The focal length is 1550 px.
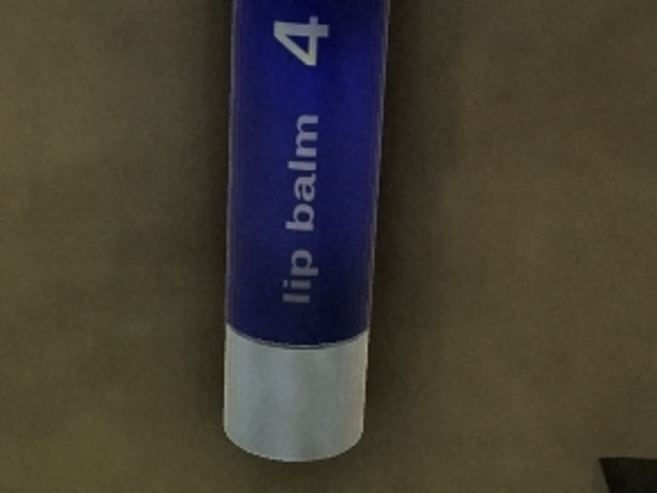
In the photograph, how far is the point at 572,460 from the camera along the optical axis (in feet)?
0.650

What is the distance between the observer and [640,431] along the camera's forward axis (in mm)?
197

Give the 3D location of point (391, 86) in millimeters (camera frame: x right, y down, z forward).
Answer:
(7, -19, 182)

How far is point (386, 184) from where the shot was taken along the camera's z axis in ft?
0.609

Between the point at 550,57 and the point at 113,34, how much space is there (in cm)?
5.1

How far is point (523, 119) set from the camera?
0.183 meters

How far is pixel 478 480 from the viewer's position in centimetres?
19.9

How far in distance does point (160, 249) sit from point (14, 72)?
0.090 ft

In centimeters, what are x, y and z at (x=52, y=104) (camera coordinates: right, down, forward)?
(-3.2, -1.7, 18.2)

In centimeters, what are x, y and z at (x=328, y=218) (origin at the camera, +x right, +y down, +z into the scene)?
(0.0, -0.3, 16.9)

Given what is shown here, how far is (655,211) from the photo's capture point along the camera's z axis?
7.35 inches

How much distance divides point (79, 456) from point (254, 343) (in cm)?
3.6

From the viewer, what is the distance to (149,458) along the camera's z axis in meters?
0.198

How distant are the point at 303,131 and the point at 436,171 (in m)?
0.025

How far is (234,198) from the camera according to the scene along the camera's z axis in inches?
6.81

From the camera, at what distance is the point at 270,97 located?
165 mm

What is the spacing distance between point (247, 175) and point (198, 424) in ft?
0.135
